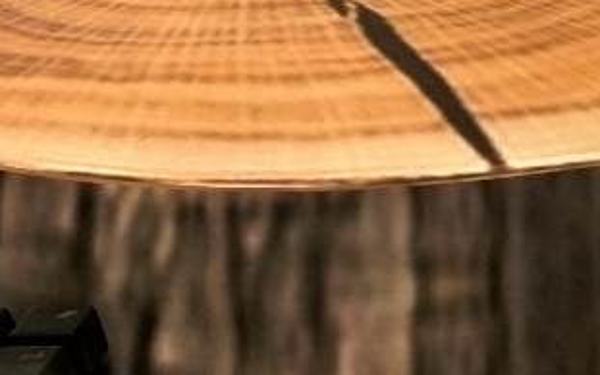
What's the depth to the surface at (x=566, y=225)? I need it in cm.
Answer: 37.3 cm
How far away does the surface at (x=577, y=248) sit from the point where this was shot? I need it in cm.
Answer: 37.5 cm
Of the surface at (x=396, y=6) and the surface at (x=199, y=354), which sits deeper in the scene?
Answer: the surface at (x=396, y=6)
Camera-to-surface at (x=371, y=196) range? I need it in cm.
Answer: 36.6 cm
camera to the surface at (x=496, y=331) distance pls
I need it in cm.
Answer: 37.3 cm
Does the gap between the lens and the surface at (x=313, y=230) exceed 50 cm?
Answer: no
